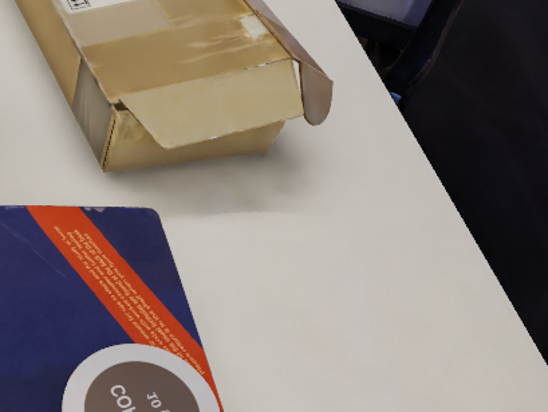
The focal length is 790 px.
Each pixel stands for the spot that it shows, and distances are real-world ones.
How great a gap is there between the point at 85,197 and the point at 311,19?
1.069 feet

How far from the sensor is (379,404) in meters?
0.415

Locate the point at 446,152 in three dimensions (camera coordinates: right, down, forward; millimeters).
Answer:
(184, -59, 929)

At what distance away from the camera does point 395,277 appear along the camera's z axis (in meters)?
0.490

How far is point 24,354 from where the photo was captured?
30.0cm

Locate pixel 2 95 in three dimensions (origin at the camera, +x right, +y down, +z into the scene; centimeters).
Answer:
(-17.2, -7.0, 48.0)

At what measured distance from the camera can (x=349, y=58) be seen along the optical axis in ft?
2.186

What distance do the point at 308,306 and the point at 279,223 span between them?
63 mm

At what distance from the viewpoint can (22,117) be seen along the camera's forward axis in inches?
18.60

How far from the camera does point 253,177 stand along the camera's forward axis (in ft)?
1.675

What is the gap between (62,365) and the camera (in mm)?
303

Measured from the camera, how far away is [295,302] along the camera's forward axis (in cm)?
44.4

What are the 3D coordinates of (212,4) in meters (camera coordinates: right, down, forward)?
(-0.040, -0.129, 0.510)

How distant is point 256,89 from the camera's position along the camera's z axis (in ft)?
1.536
